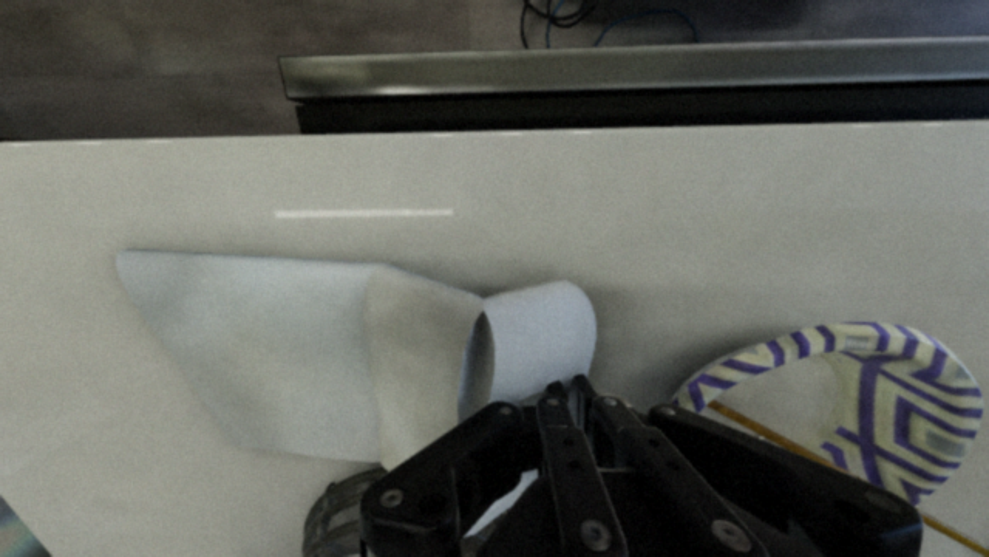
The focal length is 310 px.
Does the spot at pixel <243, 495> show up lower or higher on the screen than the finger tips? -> lower
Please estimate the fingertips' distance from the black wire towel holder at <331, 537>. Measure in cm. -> 17 centimeters
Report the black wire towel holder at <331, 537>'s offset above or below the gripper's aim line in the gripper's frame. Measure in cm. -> 10 centimeters down
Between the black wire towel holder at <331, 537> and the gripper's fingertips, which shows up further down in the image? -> the black wire towel holder at <331, 537>
